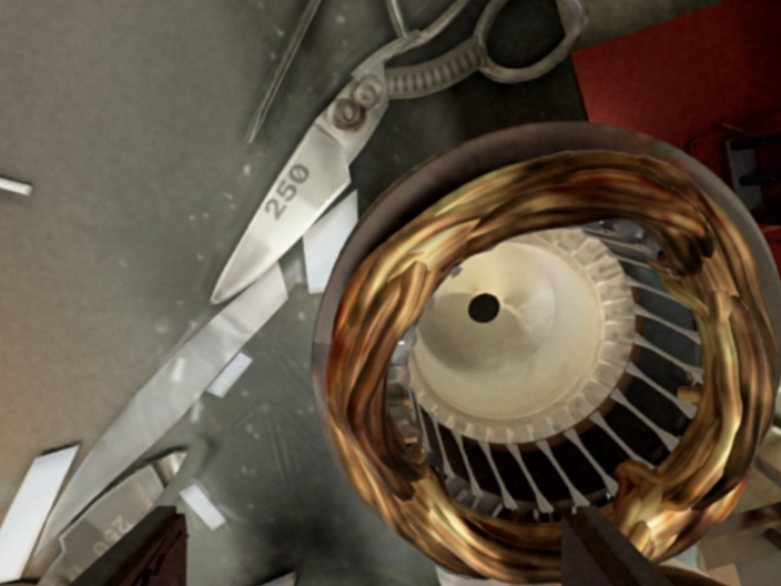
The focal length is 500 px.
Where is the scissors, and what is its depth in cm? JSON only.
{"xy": [105, 513], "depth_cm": 29.7}
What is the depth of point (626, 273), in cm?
17.1
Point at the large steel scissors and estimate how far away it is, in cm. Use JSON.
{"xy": [314, 190], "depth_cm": 26.1}
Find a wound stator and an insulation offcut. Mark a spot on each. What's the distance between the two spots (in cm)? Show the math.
Wound stator: pixel (372, 423), depth ≈ 11.8 cm
Insulation offcut: pixel (33, 508), depth ≈ 30.3 cm
Offset across the image ≈ 23.4 cm
Depth offset = 30.3 - 11.8 = 18.5 cm
Distance = √(offset across the image² + depth offset²) = √(23.4² + 18.5²) = 29.8 cm
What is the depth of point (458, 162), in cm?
12.9
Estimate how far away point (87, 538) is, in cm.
29.9
